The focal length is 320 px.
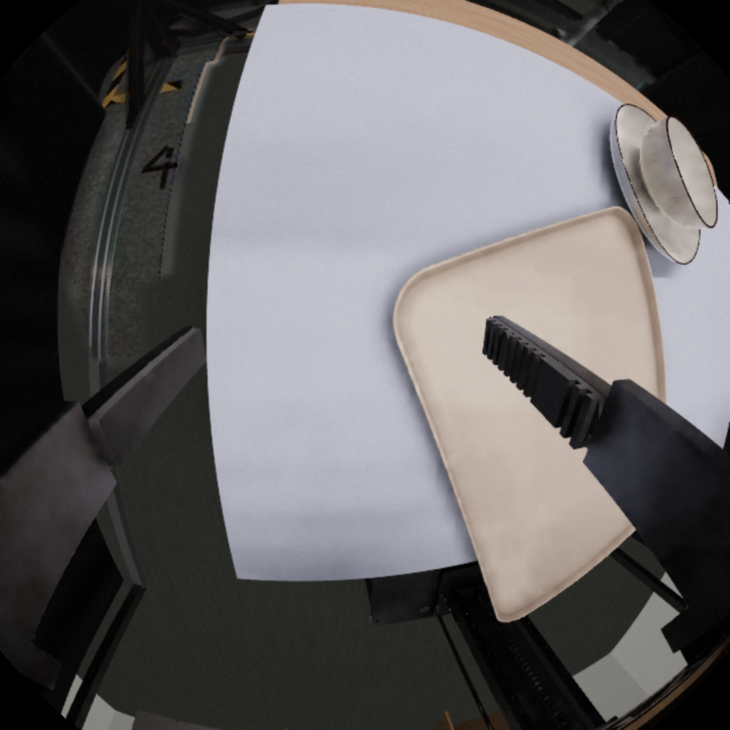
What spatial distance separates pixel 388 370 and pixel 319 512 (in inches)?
4.36

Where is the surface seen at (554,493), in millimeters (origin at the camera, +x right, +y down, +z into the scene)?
(170, 115, 235)

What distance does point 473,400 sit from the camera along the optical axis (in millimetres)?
208

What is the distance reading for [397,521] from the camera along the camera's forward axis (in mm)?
216

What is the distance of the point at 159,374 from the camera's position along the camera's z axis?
0.07m

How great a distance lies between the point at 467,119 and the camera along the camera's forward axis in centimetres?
18.0

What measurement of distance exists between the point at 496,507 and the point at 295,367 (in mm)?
190

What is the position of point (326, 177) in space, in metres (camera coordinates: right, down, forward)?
(-0.024, -0.117, 0.175)

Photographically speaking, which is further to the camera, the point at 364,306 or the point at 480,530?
the point at 480,530

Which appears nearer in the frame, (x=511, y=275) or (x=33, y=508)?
(x=33, y=508)

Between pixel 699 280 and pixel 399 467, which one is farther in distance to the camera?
pixel 699 280

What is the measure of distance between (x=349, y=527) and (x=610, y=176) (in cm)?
39.0

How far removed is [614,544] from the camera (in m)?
0.26

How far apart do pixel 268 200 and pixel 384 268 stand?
85 mm

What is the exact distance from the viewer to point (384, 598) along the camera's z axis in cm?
63.7

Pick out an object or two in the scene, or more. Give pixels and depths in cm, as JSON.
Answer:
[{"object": "white bowl", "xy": [688, 202], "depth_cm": 14.7}]

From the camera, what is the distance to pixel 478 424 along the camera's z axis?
0.21m

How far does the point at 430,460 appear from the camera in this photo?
0.21 meters
